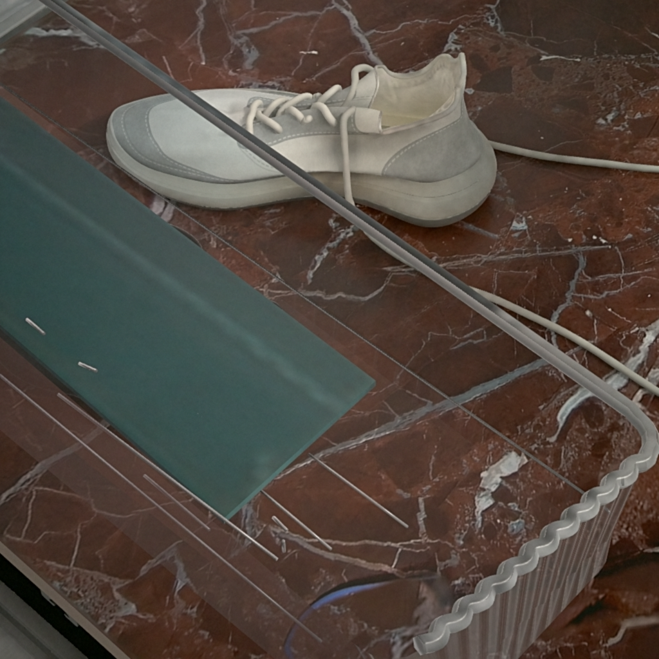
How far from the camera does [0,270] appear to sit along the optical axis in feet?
2.03

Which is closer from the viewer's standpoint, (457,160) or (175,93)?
(175,93)

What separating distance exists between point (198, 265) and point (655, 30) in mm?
646

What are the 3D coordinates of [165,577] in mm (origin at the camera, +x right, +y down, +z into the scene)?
(-88, 132, 927)

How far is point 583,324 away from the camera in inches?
40.74

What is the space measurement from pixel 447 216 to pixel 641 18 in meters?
0.24

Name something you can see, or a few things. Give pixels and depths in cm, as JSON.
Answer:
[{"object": "white shoe lace", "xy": [580, 342], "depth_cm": 102.1}]

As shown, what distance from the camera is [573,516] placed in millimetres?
502

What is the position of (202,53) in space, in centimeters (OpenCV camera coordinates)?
(-8.6, -18.7, 117.5)

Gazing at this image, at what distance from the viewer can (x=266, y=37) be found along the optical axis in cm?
118.5

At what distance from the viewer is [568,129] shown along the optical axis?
1.13m

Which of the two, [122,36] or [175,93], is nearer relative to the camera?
[175,93]

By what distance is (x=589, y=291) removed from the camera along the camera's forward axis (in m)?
1.05

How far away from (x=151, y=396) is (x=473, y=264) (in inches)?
19.98

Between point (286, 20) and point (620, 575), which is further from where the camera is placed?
point (286, 20)

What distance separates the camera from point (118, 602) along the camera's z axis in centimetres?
91.8

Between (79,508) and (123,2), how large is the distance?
0.41 metres

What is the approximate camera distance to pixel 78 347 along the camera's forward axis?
1.948ft
